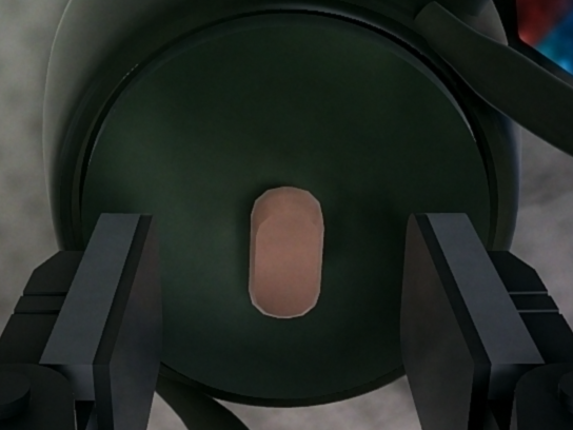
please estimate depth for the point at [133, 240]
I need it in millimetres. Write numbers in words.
One hundred eleven millimetres

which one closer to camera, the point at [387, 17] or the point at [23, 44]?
The point at [387, 17]

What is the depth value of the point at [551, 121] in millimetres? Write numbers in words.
One hundred thirty-four millimetres

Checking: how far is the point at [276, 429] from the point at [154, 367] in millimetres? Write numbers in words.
One hundred thirty millimetres

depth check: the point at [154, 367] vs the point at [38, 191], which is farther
The point at [38, 191]

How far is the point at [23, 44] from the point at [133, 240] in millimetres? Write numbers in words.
One hundred seven millimetres

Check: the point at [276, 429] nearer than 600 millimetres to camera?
Yes

